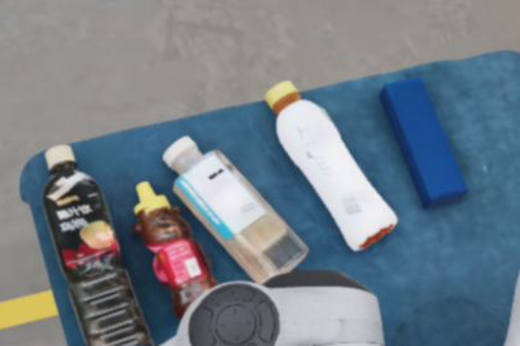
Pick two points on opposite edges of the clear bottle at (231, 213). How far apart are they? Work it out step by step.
Physical size: about 7.1 cm
Edge pixels: (211, 233), (257, 191)
Size in pixels = sqrt((257 - 211)^2 + (233 - 191)^2) = 62 px
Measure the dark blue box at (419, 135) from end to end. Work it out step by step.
Physical size: about 17.0 cm
Edge pixels: (398, 81), (447, 203)
Size in pixels = sqrt((447 - 398)^2 + (203 - 81)^2) = 131 px
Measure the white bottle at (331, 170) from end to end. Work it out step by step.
Physical size: about 20.7 cm
Edge pixels: (282, 97), (378, 239)
Size in pixels = sqrt((378 - 282)^2 + (239 - 97)^2) = 171 px
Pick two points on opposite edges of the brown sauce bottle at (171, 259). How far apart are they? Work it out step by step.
Physical size: about 5.7 cm
Edge pixels: (154, 268), (200, 245)
Size in pixels = sqrt((200 - 154)^2 + (268 - 245)^2) = 51 px
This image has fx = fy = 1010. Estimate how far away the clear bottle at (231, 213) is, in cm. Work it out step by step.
Depth = focal length * physical size / size in pixels = 1010 * 7.1 / 62 = 115.7 cm
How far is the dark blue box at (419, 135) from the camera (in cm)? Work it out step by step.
Depth = focal length * physical size / size in pixels = 1010 * 17.0 / 131 = 131.1 cm
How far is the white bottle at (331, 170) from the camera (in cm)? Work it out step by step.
Depth = focal length * physical size / size in pixels = 1010 * 20.7 / 171 = 122.3 cm
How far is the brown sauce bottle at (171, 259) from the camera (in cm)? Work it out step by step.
Depth = focal length * physical size / size in pixels = 1010 * 5.7 / 51 = 112.9 cm
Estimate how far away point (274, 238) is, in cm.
115.4
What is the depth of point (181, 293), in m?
1.107
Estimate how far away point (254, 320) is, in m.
0.793
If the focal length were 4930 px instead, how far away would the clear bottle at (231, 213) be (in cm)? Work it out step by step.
Depth = focal length * physical size / size in pixels = 4930 * 7.1 / 62 = 564.6 cm
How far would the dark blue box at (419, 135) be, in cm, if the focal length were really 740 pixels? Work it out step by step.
Depth = focal length * physical size / size in pixels = 740 * 17.0 / 131 = 96.0 cm
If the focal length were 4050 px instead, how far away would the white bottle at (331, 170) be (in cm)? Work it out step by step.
Depth = focal length * physical size / size in pixels = 4050 * 20.7 / 171 = 490.3 cm
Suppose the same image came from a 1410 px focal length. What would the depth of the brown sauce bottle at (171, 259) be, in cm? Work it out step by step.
Depth = focal length * physical size / size in pixels = 1410 * 5.7 / 51 = 157.6 cm
